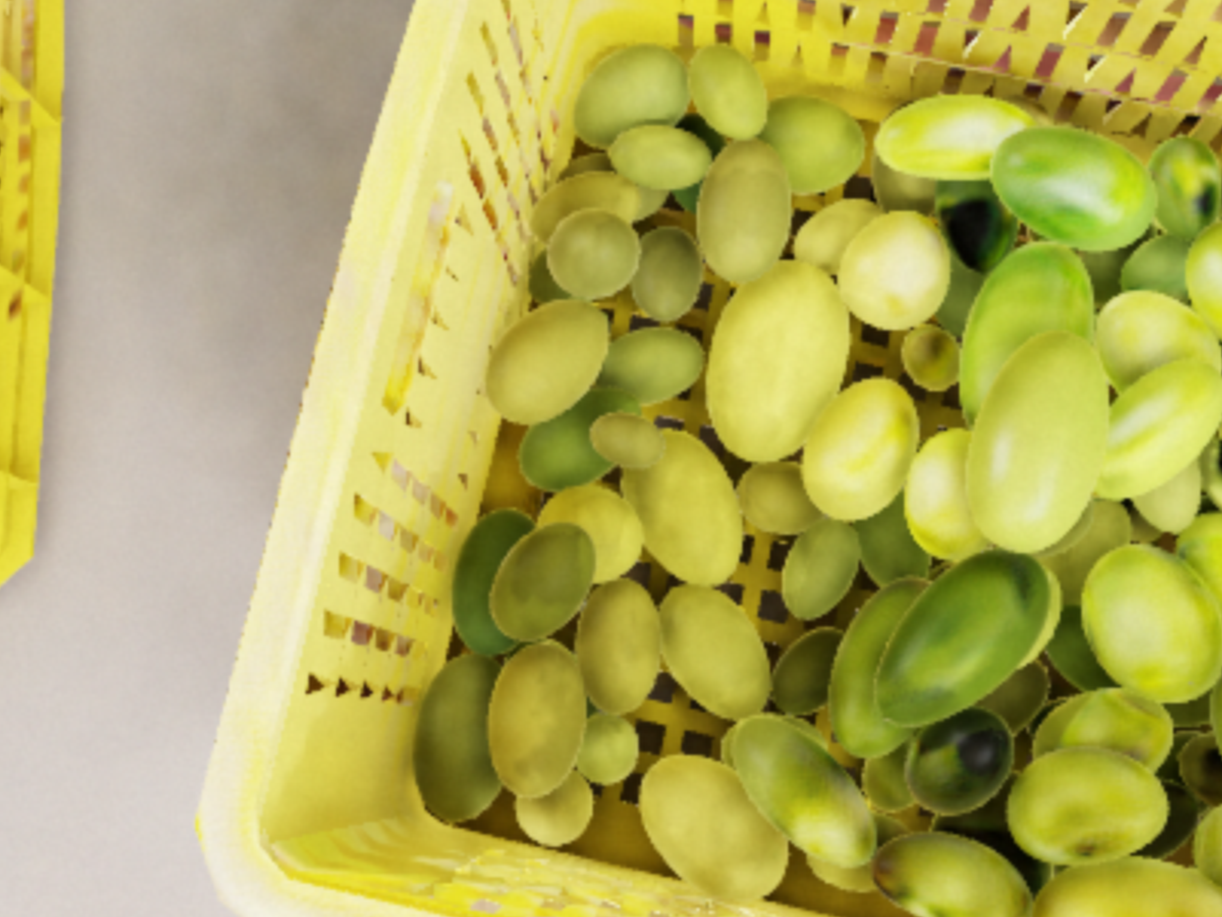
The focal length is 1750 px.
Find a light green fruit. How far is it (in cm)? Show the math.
Pixel: (1052, 472)
Endpoints: (1012, 549), (1066, 330)
Size in pixels = sqrt((1066 - 1012)^2 + (549 - 330)^2) = 226 px
Actual size ≈ 7.9 cm
Distance from the camera = focal length * actual size / size in pixels = 1750 * 7.9 / 226 = 61.2 cm
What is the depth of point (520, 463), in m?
0.679
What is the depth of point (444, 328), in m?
0.566
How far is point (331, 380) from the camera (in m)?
0.465
